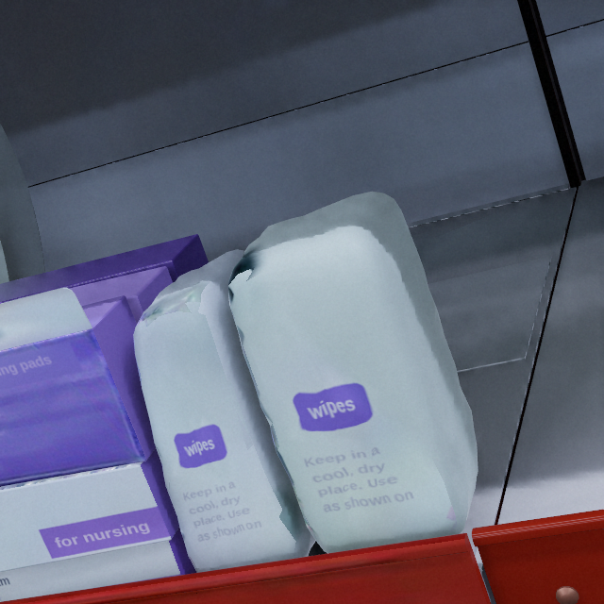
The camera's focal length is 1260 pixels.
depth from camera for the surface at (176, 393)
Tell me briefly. The camera is 52.0 cm from the surface at (176, 393).
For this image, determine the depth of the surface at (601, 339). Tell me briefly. The surface at (601, 339) sits about 67.3 cm away.
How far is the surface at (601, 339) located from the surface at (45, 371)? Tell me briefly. Best guess: 30.3 cm.
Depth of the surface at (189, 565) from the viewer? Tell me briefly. Maybe 56.2 cm.
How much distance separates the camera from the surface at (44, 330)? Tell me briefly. 52.0 cm or so.
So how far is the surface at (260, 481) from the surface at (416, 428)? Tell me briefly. My estimate is 7.3 cm.
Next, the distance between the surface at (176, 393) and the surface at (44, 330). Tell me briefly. About 6.0 cm apart.
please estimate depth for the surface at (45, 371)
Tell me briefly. Its depth is about 52.9 cm.
